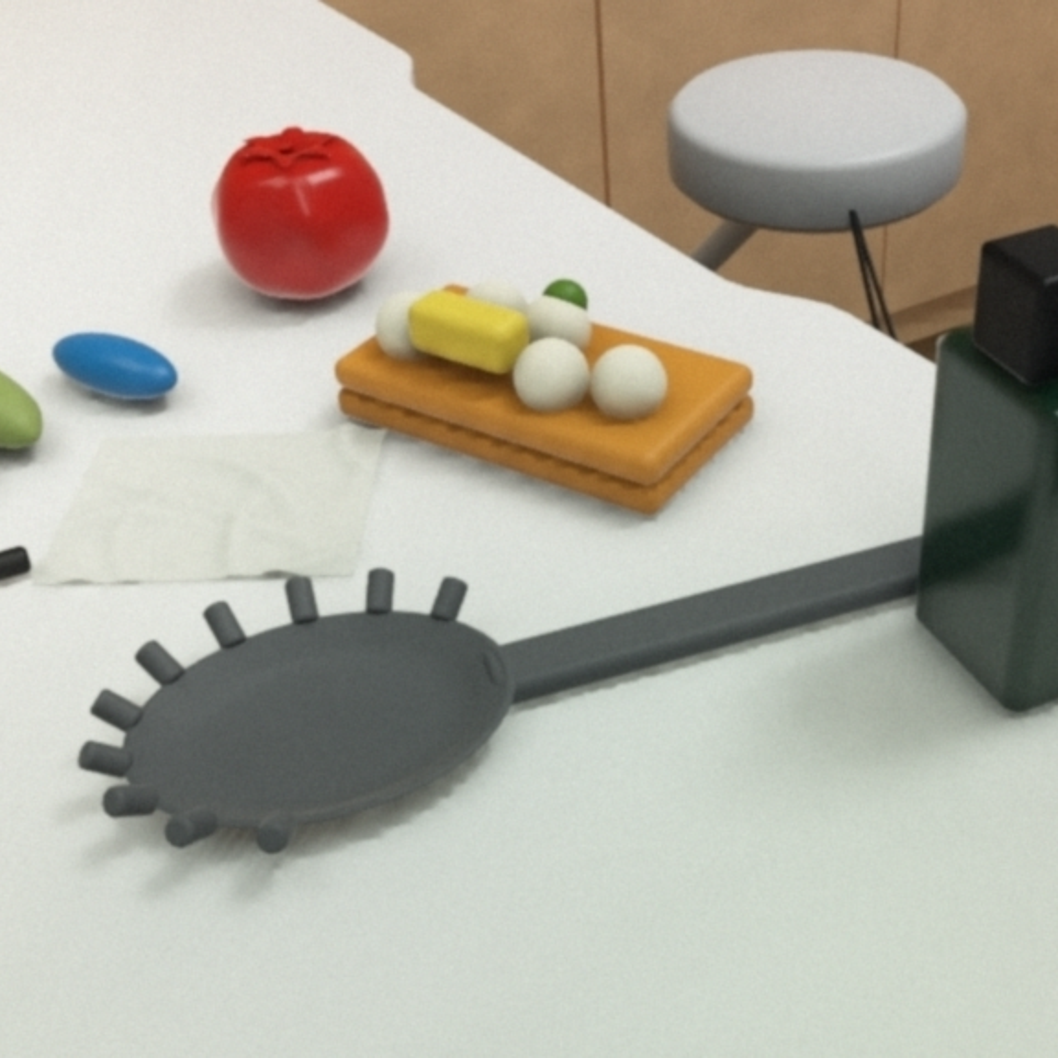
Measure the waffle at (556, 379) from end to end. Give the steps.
Physical size ≈ 15.6 cm
Opposite edges: (374, 319), (732, 438)
Apparent size = √((732 - 374)² + (438 - 319)²) = 377 px
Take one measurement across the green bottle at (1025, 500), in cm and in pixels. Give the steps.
Physical size ≈ 15.7 cm
Opposite edges: (1008, 709), (1049, 224)
Apparent size = √((1049 - 1008)² + (709 - 224)²) = 487 px
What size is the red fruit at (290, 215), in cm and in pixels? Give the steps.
Physical size ≈ 8.0 cm
Opposite edges: (216, 235), (383, 191)
Apparent size = √((383 - 216)² + (235 - 191)²) = 173 px
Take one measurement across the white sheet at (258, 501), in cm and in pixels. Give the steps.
Physical size ≈ 12.1 cm
Opposite edges: (68, 508), (370, 498)
Apparent size = √((370 - 68)² + (508 - 498)²) = 302 px
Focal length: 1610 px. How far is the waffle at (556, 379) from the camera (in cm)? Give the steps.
Depth = focal length · physical size / apparent size = 1610 · 15.6 / 377 = 66.6 cm
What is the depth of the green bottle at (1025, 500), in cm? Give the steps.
Depth = focal length · physical size / apparent size = 1610 · 15.7 / 487 = 51.9 cm
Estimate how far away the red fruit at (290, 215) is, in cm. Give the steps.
Depth = focal length · physical size / apparent size = 1610 · 8.0 / 173 = 74.5 cm
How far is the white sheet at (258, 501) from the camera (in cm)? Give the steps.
Depth = focal length · physical size / apparent size = 1610 · 12.1 / 302 = 64.5 cm
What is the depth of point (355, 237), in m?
0.747
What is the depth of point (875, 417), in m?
0.677
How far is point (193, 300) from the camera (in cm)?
78.1
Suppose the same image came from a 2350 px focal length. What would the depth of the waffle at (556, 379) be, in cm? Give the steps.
Depth = focal length · physical size / apparent size = 2350 · 15.6 / 377 = 97.2 cm
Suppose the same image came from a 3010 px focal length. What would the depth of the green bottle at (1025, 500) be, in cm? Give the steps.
Depth = focal length · physical size / apparent size = 3010 · 15.7 / 487 = 97.0 cm
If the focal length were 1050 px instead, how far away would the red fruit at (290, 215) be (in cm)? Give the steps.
Depth = focal length · physical size / apparent size = 1050 · 8.0 / 173 = 48.6 cm
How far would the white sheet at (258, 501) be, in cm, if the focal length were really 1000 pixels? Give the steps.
Depth = focal length · physical size / apparent size = 1000 · 12.1 / 302 = 40.1 cm
